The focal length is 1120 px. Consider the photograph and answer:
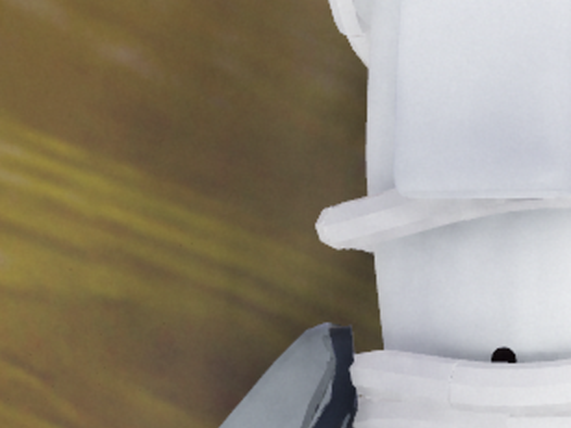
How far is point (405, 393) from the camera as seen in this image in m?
0.102

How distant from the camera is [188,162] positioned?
0.886 ft

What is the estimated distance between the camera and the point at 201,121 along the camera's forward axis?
26.9cm

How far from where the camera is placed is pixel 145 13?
27.3 centimetres

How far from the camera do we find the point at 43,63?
0.919 feet

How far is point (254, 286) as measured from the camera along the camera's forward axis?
0.266 metres

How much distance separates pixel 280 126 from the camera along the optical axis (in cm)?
26.3
